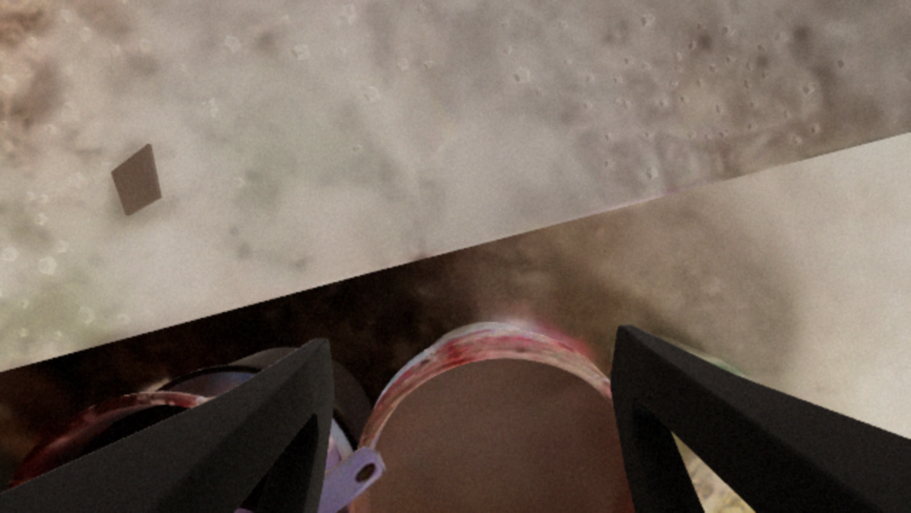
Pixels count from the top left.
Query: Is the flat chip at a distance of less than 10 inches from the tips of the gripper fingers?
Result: yes
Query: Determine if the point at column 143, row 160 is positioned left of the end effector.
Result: yes
